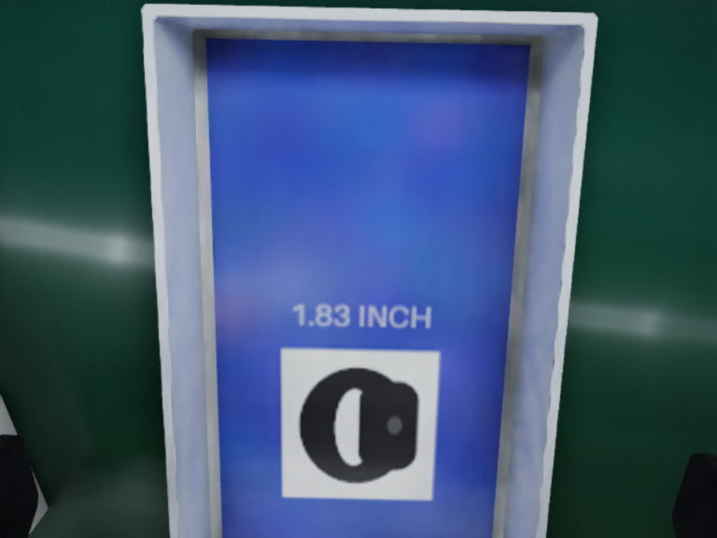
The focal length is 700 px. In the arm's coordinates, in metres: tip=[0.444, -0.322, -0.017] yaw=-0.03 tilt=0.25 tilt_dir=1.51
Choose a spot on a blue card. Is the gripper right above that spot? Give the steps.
Blue card: pixel (363, 168)
Going straight down, the gripper lands at: (357, 371)
Offset right in the image: about 0.001 m
Offset up in the image: about 0.042 m
Image right, in the arm's axes = (cos(yaw), sin(yaw)) = (cos(-0.03), sin(-0.03)) = (1.000, -0.030)
Image up, in the arm's axes = (-sin(yaw), cos(yaw)) = (0.030, 1.000)
Move = offset right * image right + offset up * image up = 0.001 * (1.000, -0.030) + 0.042 * (0.030, 1.000) = (0.002, 0.042) m
Goal = tip + move = (0.444, -0.322) + (0.002, 0.042) = (0.446, -0.280) m
Length of the move = sqrt(0.002^2 + 0.042^2) = 0.042 m
Lined up (within 0.02 m)? 0.042 >= 0.02, so no
